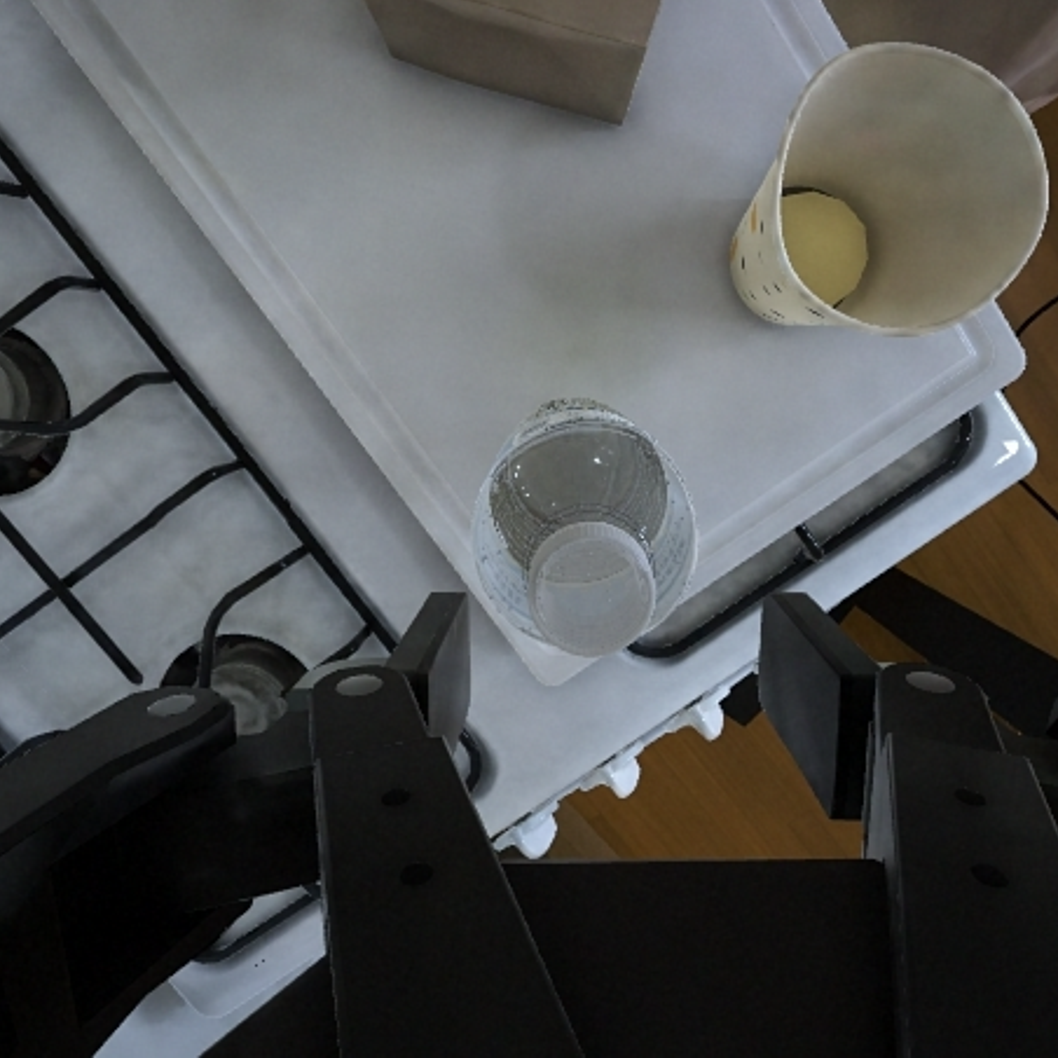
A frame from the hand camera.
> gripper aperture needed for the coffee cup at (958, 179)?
Looks like 3.9 inches.
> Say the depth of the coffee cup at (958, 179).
Its depth is about 10.1 inches.
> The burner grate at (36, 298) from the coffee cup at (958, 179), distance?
I get 16.1 inches.
